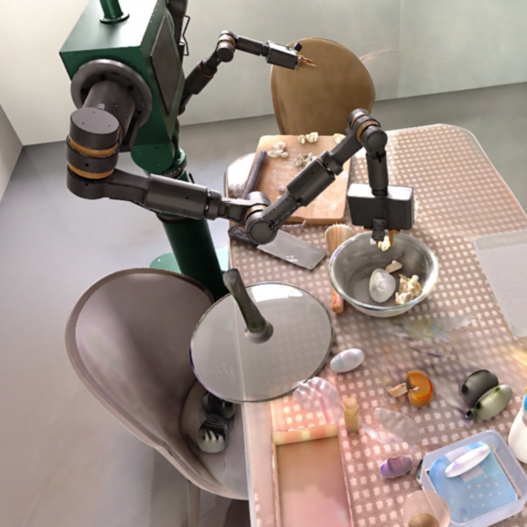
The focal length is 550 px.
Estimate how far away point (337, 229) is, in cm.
140.1
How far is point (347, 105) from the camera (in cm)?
220.3
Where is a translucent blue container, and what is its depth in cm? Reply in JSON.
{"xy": [487, 487], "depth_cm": 93.8}
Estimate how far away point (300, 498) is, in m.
1.002
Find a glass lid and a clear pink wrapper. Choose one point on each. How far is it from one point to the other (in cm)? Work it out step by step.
Glass lid: at (242, 332), depth ~ 123.7 cm
Clear pink wrapper: at (320, 389), depth ~ 114.2 cm
Difference across the image ~ 20.9 cm
Depth difference = 123.7 - 114.2 = 9.5 cm
Total distance = sqrt(difference across the image**2 + depth difference**2) = sqrt(20.9**2 + 9.5**2) = 23.0 cm
